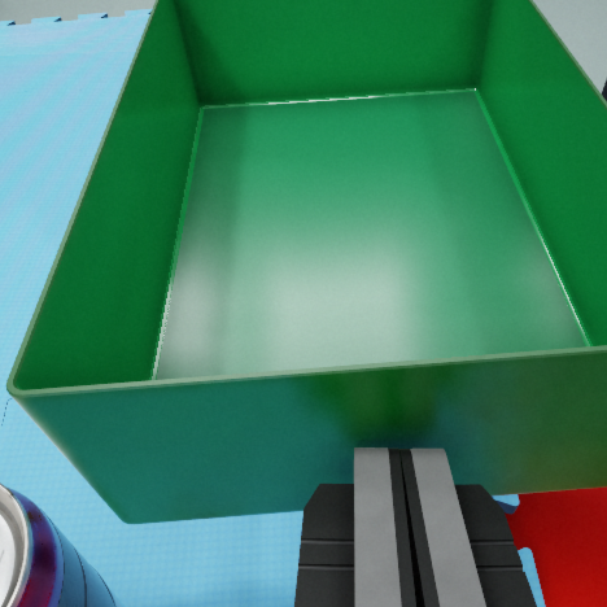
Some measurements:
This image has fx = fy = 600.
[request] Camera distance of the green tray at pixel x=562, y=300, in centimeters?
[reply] The distance from the camera to the green tray at pixel x=562, y=300 is 14.2 cm.
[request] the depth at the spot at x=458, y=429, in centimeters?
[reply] In this image, the depth of the spot at x=458, y=429 is roughly 9.1 cm.
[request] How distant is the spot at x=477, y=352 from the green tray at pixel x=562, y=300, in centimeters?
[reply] Measured point to point, the green tray at pixel x=562, y=300 and the spot at x=477, y=352 are 2.8 cm apart.
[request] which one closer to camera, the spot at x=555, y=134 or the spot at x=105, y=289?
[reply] Comparing the spot at x=555, y=134 with the spot at x=105, y=289, the nearer to the camera is the spot at x=105, y=289.
